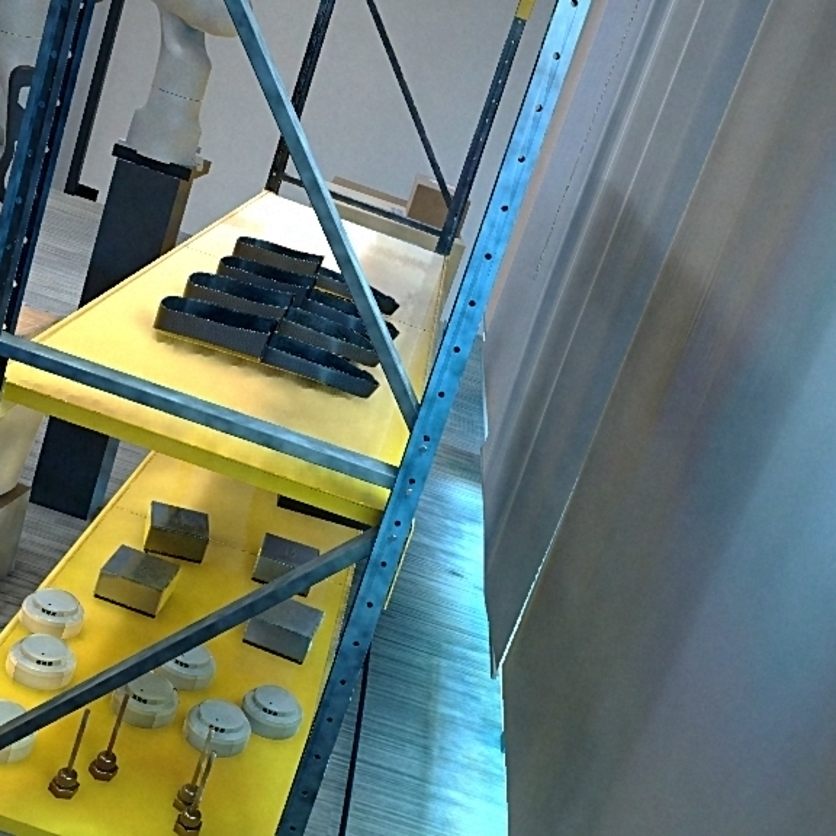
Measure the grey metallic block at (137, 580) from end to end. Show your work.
Actual size ≈ 13.2 cm
Edges: (101, 568), (171, 593)
Size in pixels = √((171 - 101)² + (593 - 568)²) = 74 px
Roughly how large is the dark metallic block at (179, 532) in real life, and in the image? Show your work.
Actual size ≈ 11.9 cm
Edges: (145, 525), (208, 539)
Size in pixels = √((208 - 145)² + (539 - 525)²) = 65 px
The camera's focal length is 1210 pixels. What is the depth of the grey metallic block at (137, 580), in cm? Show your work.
Depth = focal length × actual size / size in pixels = 1210 × 13.2 / 74 = 215.8 cm
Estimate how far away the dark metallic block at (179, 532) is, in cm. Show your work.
Depth = focal length × actual size / size in pixels = 1210 × 11.9 / 65 = 221.5 cm
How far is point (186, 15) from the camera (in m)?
2.43
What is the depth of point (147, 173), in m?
2.55
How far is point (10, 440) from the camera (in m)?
2.24
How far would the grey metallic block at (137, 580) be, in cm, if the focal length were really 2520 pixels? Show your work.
Depth = focal length × actual size / size in pixels = 2520 × 13.2 / 74 = 449.5 cm
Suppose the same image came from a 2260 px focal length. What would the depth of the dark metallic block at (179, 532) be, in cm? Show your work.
Depth = focal length × actual size / size in pixels = 2260 × 11.9 / 65 = 413.8 cm
